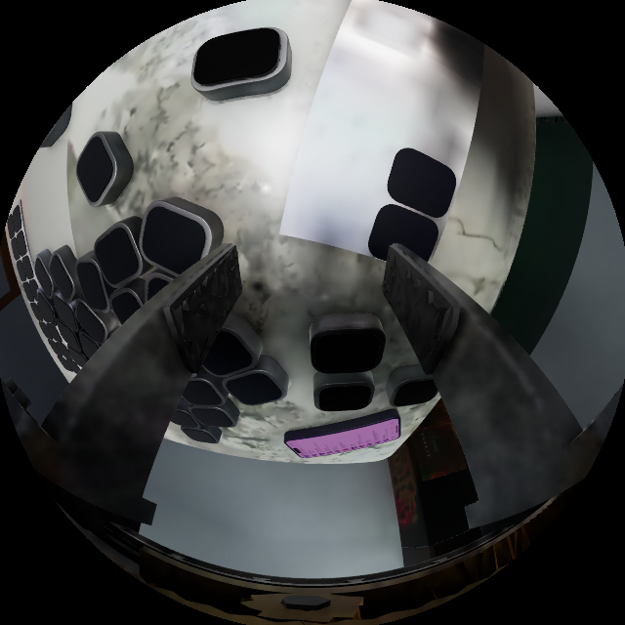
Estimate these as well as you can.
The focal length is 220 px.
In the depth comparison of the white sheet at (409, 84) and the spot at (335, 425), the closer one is the white sheet at (409, 84).
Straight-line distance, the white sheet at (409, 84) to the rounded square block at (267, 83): 9 centimeters.
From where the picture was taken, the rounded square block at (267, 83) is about 8 centimeters away.
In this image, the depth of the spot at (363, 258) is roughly 15 centimeters.
